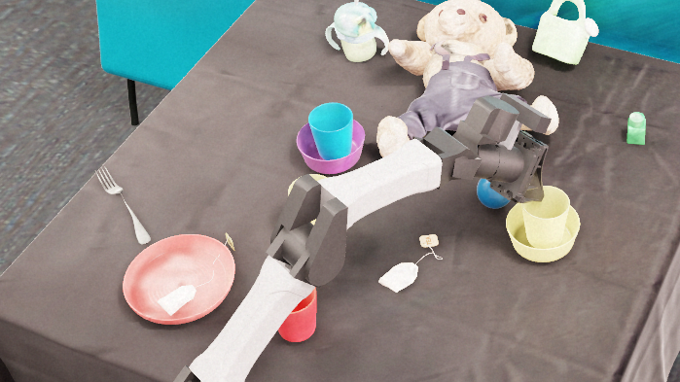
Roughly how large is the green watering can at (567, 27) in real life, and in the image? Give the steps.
Actual span ≈ 11.8 cm
Edges: (548, 56), (584, 3)
Span in pixels = sqrt((584 - 548)^2 + (56 - 3)^2) = 64 px
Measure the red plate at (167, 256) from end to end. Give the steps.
Actual span ≈ 17.9 cm
Edges: (125, 297), (234, 261)
Span in pixels = sqrt((234 - 125)^2 + (297 - 261)^2) = 115 px
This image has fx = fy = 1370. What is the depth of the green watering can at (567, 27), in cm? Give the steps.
Distance = focal length * actual span / span in pixels = 1370 * 11.8 / 64 = 252.6 cm
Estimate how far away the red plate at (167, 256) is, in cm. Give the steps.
Distance = focal length * actual span / span in pixels = 1370 * 17.9 / 115 = 213.2 cm
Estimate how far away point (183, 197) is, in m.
2.358
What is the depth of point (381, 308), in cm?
215.6
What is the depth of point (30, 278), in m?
2.235
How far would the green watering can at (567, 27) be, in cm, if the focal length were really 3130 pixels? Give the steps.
Distance = focal length * actual span / span in pixels = 3130 * 11.8 / 64 = 577.1 cm
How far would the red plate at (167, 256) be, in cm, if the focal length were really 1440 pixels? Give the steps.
Distance = focal length * actual span / span in pixels = 1440 * 17.9 / 115 = 224.1 cm
